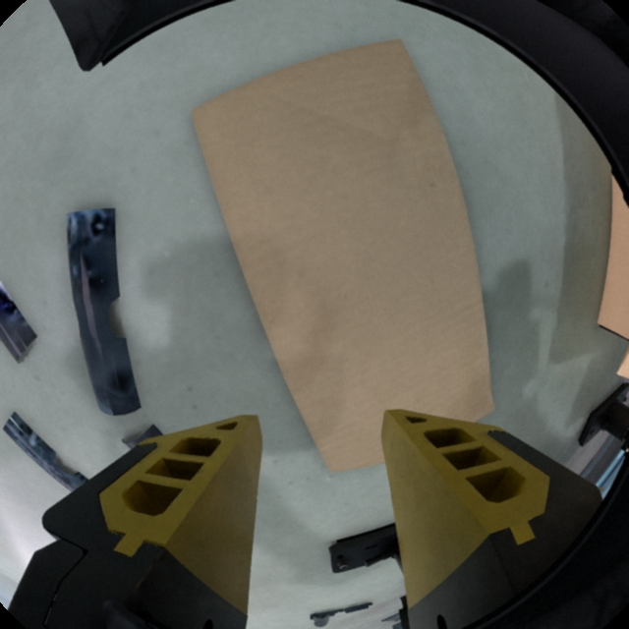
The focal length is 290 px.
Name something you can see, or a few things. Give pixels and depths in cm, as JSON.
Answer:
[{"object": "housing", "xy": [116, 376], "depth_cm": 13.8}, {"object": "flat cardboard sheet", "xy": [351, 320], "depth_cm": 16.1}]

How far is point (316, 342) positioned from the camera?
16.1cm

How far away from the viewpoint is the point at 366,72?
12.1 centimetres

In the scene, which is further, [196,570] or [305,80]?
[305,80]

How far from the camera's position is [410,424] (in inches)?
2.91

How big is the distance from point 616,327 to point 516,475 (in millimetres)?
369

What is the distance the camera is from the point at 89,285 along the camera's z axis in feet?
0.392

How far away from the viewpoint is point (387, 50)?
11.8 cm

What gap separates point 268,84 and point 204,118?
0.119 ft

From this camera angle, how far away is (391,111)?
0.131 m

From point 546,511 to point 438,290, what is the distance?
0.152m

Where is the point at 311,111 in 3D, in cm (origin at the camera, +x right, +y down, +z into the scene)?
(-0.2, -10.2, 12.3)

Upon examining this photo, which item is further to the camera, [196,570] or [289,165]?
[289,165]

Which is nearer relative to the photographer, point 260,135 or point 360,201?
point 260,135

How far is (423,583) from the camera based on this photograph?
4.6 centimetres

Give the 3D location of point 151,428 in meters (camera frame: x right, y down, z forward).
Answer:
(-0.104, 0.073, 0.158)

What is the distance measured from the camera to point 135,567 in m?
0.023

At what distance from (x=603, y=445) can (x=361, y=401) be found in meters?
0.833
